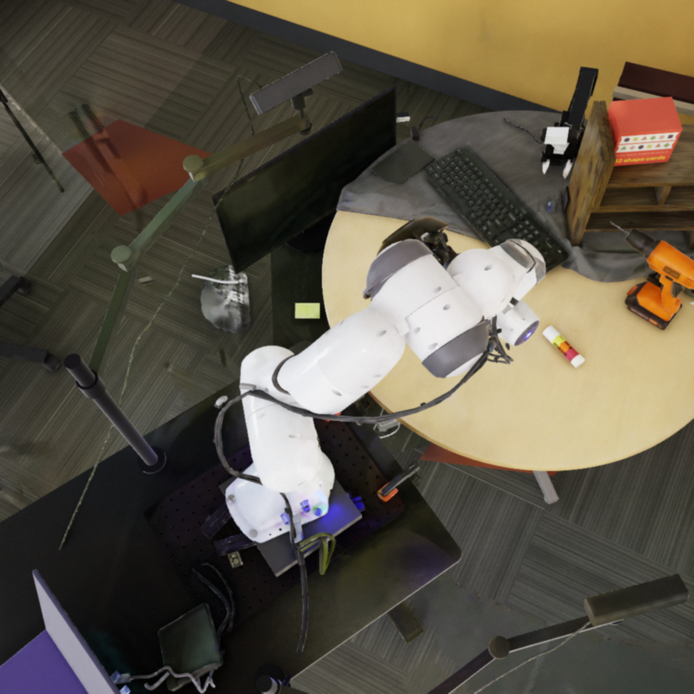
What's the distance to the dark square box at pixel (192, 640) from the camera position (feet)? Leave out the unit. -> 5.0
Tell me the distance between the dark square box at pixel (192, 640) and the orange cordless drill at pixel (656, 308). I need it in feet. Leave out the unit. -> 4.1
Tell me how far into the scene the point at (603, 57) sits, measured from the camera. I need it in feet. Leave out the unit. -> 9.2
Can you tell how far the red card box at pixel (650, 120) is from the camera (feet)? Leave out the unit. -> 5.8
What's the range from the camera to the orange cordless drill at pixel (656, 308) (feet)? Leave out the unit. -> 6.3
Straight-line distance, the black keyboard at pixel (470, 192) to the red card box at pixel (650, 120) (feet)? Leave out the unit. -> 1.7
